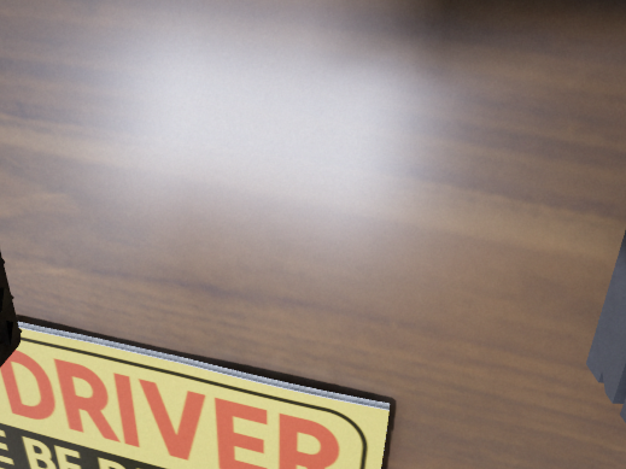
Q: Give me the depth of the point at x=432, y=450.
1: 381 millimetres
2: 179 millimetres
A: 2
Q: The point at x=103, y=420 and the point at x=454, y=171: which is further from the camera?
1: the point at x=103, y=420
2: the point at x=454, y=171
A: 1
Q: which is deeper the point at x=498, y=15 or the point at x=182, y=215
1: the point at x=498, y=15
2: the point at x=182, y=215
A: 2
Q: What's the distance to the point at x=173, y=53 from the camera position?
1: 302 millimetres
2: 210 millimetres
3: 147 millimetres
A: 3
Q: does the point at x=173, y=19 exceed 400 millimetres in distance from the camera
1: No
2: Yes
A: 1
Q: Please compute the straight-line distance between the point at x=173, y=19 and the point at x=182, y=215.
1: 31 millimetres
2: 56 millimetres
A: 2
